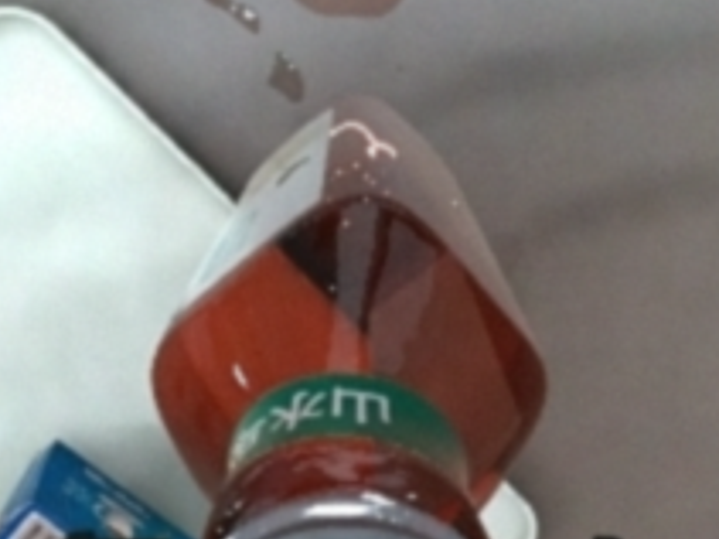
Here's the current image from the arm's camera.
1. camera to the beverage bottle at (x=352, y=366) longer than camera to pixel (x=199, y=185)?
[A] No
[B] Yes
[A]
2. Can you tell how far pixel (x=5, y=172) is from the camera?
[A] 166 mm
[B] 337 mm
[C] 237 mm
[B]
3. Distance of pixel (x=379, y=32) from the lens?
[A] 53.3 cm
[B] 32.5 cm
[B]
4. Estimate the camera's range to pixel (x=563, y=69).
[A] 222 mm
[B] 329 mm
[B]
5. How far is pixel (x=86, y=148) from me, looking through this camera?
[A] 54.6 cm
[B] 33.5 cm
[B]
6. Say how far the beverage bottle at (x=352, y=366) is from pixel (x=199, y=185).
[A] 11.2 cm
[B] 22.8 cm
[B]
